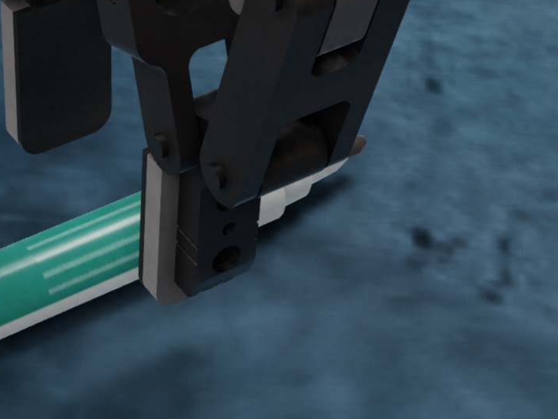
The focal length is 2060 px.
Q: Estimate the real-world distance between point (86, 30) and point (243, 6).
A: 3.9 inches
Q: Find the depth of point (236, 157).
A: 13.7 inches
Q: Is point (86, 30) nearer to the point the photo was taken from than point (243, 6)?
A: No
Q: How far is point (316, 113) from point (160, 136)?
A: 1.2 inches
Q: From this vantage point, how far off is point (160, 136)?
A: 14.5 inches
